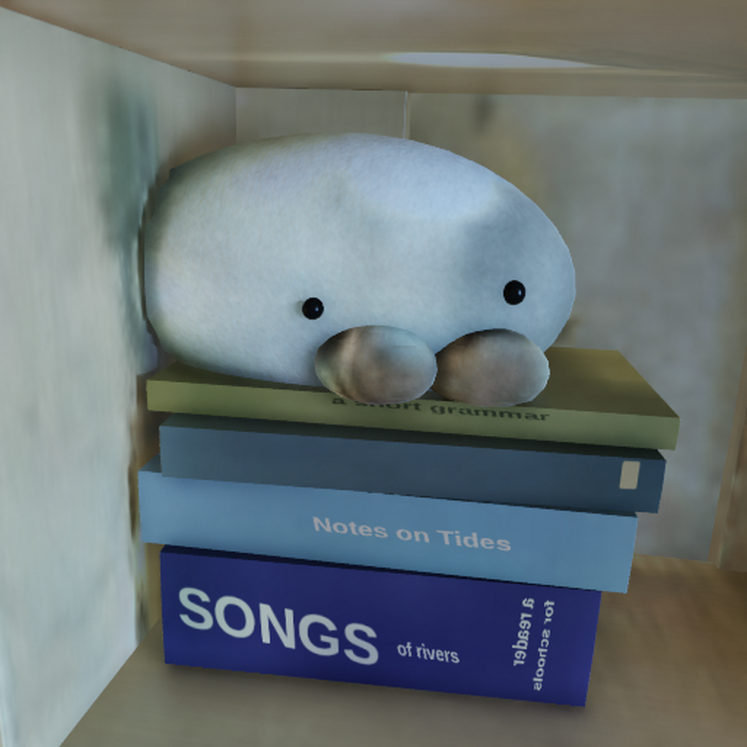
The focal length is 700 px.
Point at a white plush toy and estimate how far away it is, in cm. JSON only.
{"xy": [365, 263], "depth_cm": 25.5}
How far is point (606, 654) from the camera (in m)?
0.32
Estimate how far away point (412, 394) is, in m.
0.26
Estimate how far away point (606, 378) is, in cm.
31.9
